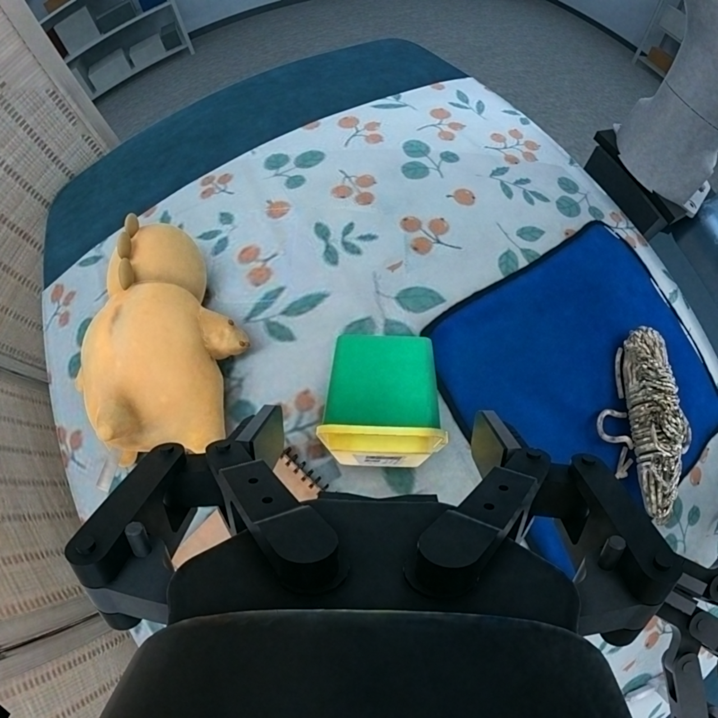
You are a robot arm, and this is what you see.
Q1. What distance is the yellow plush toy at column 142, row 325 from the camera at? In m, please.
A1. Roughly 0.204 m from the viewpoint.

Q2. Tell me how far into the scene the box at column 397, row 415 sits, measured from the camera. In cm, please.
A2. I'd say 19.5 cm.

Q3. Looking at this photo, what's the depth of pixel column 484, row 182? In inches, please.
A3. Depth: 13.7 in.

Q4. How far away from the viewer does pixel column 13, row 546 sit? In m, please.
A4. Somewhere near 0.256 m.

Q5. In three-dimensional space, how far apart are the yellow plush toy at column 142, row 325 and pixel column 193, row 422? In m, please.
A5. roughly 0.077 m

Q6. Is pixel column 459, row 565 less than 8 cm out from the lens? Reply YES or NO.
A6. YES

